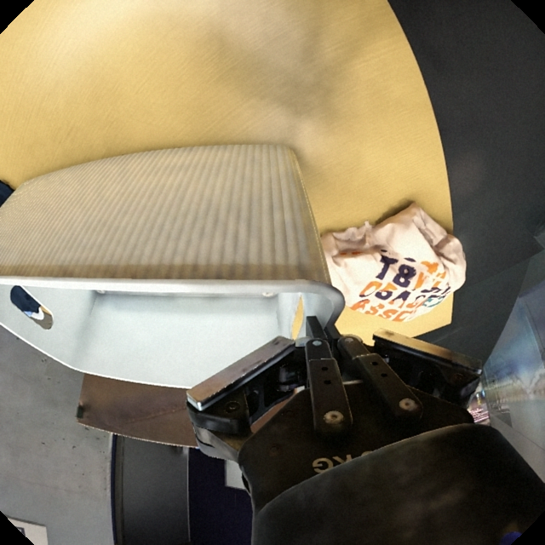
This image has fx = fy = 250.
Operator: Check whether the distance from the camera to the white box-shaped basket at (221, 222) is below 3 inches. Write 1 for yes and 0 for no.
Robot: 0
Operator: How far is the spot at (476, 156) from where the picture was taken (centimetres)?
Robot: ~86.6 centimetres
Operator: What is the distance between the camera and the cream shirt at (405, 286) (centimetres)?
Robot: ~29.0 centimetres
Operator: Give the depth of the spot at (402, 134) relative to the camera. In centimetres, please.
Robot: ~19.7 centimetres
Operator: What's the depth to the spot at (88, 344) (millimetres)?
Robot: ~351 millimetres
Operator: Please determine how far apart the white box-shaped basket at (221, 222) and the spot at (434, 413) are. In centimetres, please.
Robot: ~13.7 centimetres
